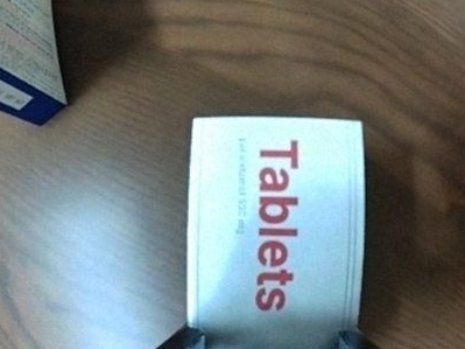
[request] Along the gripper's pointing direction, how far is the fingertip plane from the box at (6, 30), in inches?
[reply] 1.9in.
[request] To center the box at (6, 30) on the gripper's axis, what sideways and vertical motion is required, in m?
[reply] 0.145m to the left / 0.130m up.
